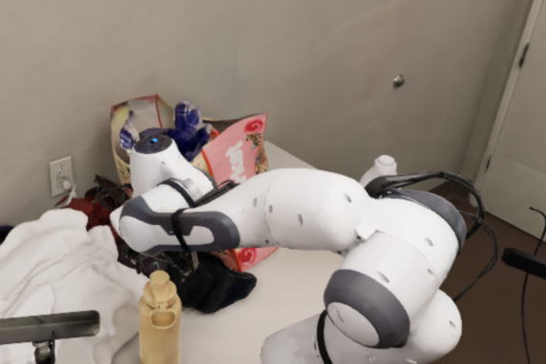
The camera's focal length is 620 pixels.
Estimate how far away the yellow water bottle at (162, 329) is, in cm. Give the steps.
Physical span ≈ 8.8 cm
Edges: (139, 329), (180, 329)
Span in the image = 180 − 139 = 41 px
Distance = focal length × physical span ÷ span in the image = 620 × 8.8 ÷ 41 = 133.1 cm
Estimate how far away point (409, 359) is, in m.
0.797
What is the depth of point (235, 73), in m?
2.064
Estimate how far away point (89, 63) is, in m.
1.691
